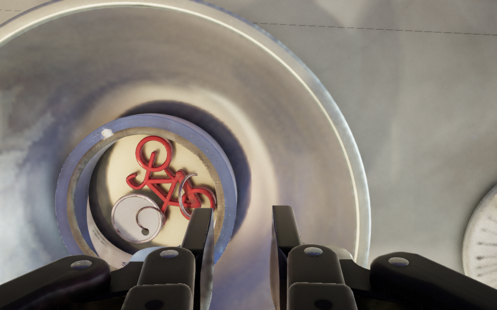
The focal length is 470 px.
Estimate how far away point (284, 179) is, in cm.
25.6
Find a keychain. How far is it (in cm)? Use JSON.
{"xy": [175, 178], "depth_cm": 26.4}
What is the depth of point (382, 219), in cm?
27.6
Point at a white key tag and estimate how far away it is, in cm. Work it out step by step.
Location: (130, 222)
Endpoints: (117, 199), (155, 237)
Span in pixels = sqrt((155 - 117)**2 + (237 - 199)**2) = 54 px
Real span ~ 3.0 cm
Depth = focal length * real span / span in pixels = 470 * 3.0 / 54 = 26.1 cm
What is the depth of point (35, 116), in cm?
23.7
